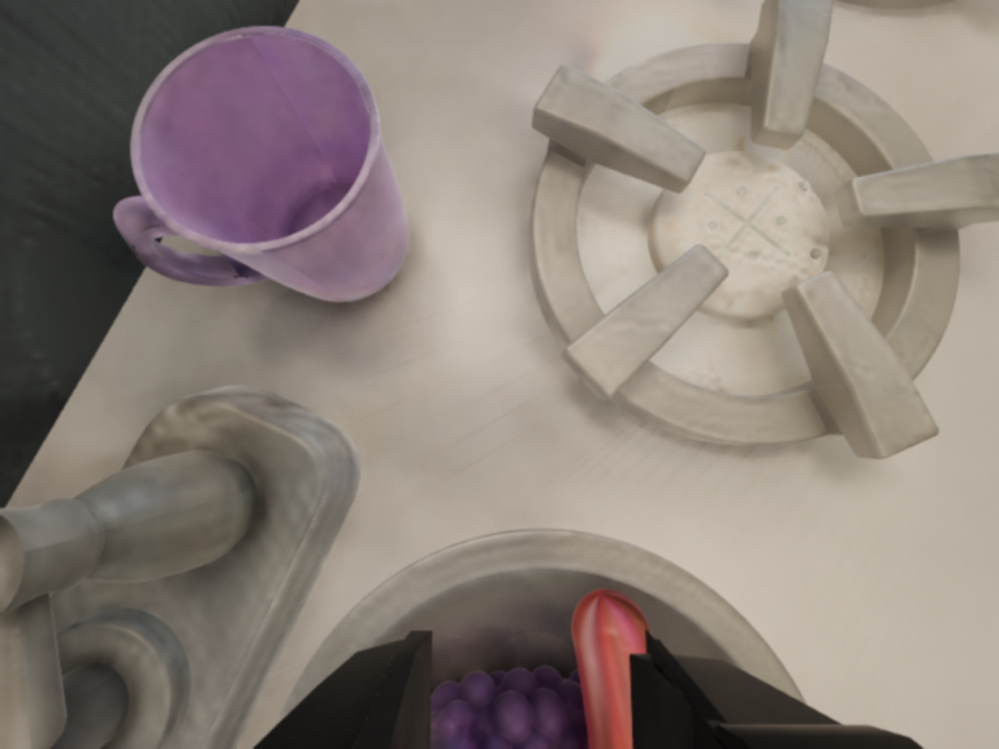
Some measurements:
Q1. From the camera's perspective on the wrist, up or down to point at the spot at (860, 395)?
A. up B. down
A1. A

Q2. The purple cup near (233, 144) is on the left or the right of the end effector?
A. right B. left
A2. B

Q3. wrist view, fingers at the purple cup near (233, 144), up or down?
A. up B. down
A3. A

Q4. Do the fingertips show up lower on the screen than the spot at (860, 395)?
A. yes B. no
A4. A

